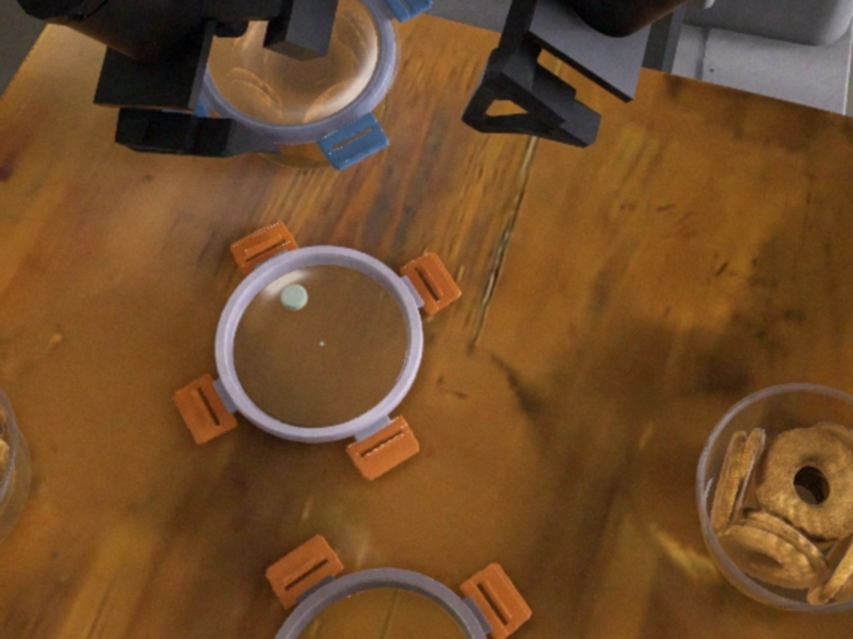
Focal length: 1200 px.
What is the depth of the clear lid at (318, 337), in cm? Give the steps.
Real size ≈ 11.9 cm
Edges: (296, 441), (338, 247)
Apparent size = sqrt((338 - 296)^2 + (441 - 247)^2) = 198 px
Distance = focal length * real size / apparent size = 1200 * 11.9 / 198 = 72.1 cm
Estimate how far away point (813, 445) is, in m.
0.641
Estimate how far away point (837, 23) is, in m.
1.268
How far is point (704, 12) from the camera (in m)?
1.283
